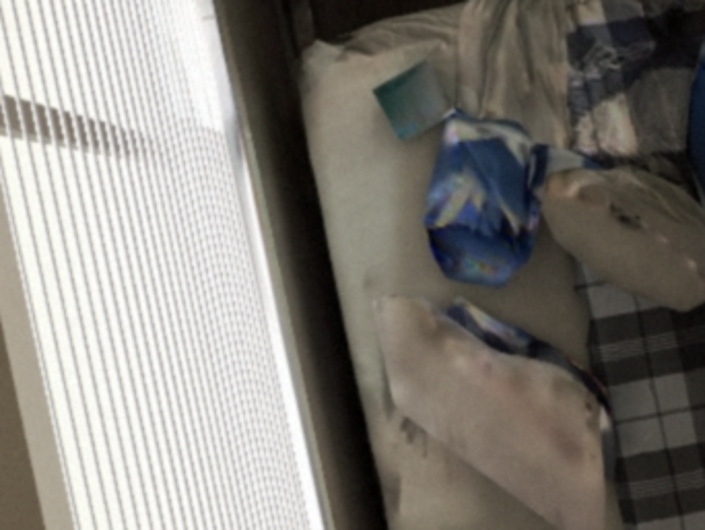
- camera depth of the beige pillow @ (635,213) (m): 2.19
- measured depth of the dark blue patterned pillow @ (506,339) (m): 2.39
- the pale pillow @ (495,432) camera depth (m): 2.29
- the white bed sheet @ (495,64) observed depth (m): 2.42
- depth of the point at (301,166) (m): 3.00
- the point at (652,166) camera range (m): 2.39
